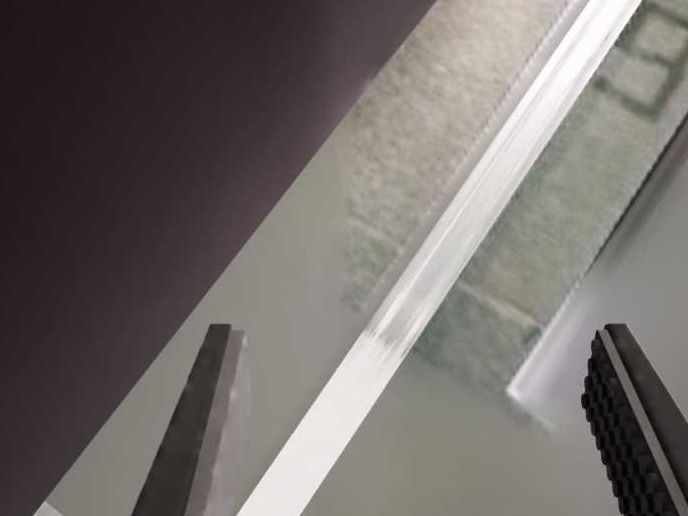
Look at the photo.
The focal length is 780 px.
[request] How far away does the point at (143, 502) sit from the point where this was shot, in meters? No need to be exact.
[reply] 0.12 meters
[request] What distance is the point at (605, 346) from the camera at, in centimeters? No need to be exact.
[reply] 15 centimeters
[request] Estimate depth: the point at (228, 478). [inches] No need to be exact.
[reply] 6 inches
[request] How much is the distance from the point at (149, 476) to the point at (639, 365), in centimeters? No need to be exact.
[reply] 9 centimeters
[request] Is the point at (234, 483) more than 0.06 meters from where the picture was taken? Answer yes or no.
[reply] Yes
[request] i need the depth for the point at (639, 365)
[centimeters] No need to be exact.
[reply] 15 centimeters
